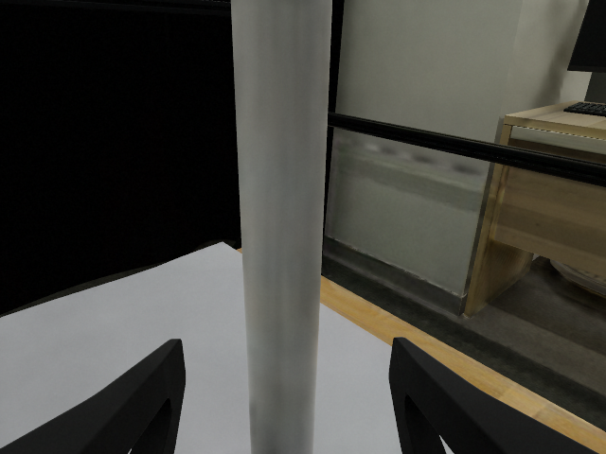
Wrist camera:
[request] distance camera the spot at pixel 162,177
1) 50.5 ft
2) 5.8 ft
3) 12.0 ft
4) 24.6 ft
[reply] 2)
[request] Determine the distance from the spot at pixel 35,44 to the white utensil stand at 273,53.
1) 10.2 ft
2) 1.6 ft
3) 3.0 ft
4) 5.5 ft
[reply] 4)
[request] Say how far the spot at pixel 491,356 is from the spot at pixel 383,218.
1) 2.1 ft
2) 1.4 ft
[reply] 1)
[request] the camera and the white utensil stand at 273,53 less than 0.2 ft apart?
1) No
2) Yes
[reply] 1)
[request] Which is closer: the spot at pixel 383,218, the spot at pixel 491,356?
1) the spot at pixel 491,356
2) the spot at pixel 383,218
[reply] 1)
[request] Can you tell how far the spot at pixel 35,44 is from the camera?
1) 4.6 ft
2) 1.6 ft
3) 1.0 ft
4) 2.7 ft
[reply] 1)
